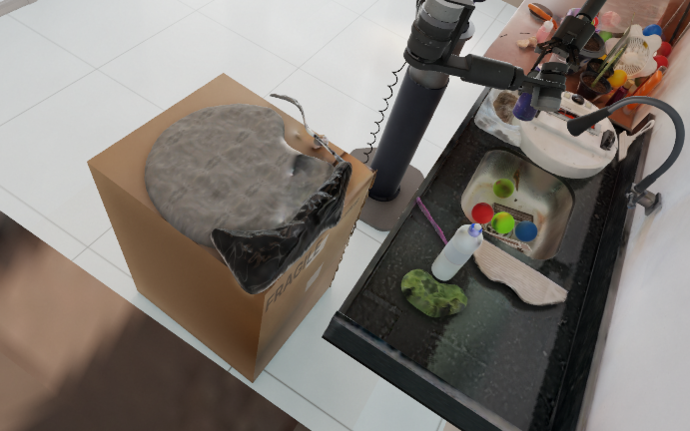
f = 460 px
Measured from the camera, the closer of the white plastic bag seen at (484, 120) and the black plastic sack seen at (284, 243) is the black plastic sack.
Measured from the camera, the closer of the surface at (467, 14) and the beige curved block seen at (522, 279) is the surface at (467, 14).
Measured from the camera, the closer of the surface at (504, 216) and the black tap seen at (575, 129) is the black tap seen at (575, 129).
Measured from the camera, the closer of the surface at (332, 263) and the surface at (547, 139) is the surface at (547, 139).
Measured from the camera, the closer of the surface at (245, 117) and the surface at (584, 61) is the surface at (245, 117).
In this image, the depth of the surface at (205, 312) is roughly 1.55 m.
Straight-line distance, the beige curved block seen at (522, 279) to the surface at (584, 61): 1.11 m.
